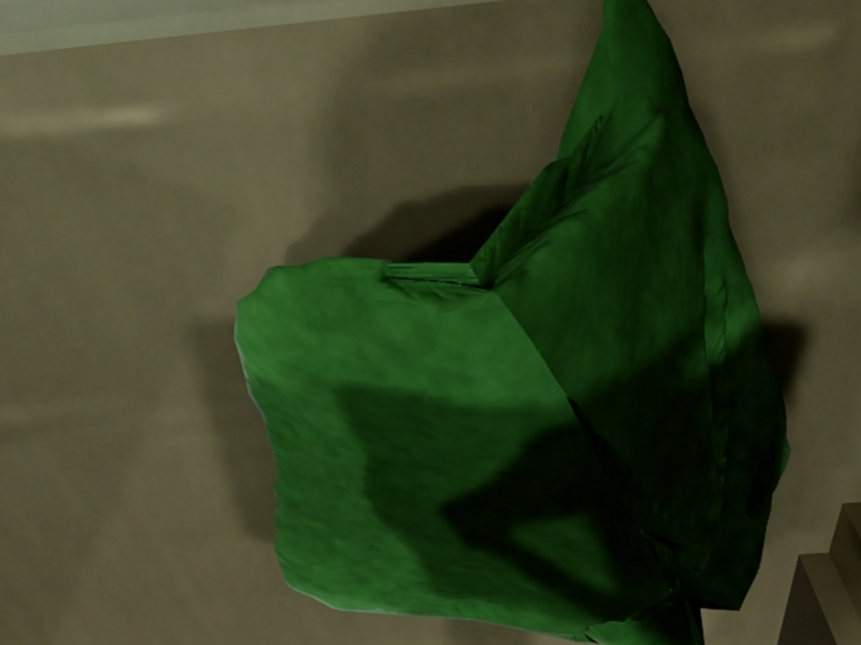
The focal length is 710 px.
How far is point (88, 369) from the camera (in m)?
0.16
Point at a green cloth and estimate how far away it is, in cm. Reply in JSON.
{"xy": [644, 299], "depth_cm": 11.5}
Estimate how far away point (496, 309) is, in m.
0.09
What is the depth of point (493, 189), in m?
0.14
